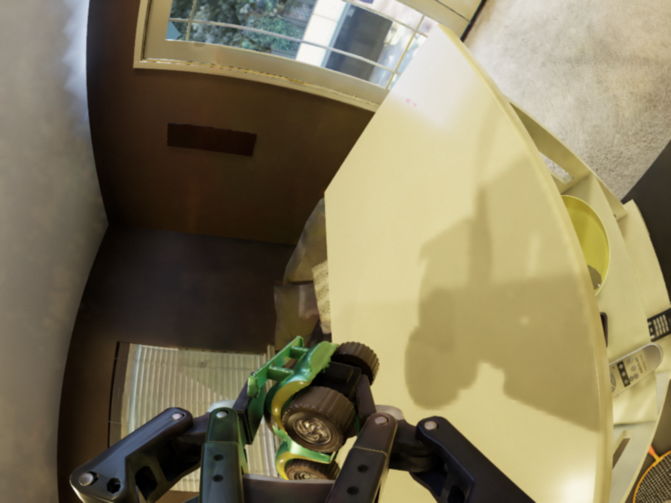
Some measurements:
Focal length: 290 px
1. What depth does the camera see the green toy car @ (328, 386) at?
~11.8 cm
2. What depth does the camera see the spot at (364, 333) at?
~24.1 cm
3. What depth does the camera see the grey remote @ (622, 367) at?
~21.9 cm
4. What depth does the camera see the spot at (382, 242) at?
~23.2 cm
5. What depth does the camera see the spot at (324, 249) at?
~206.0 cm
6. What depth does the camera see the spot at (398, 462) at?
~8.8 cm
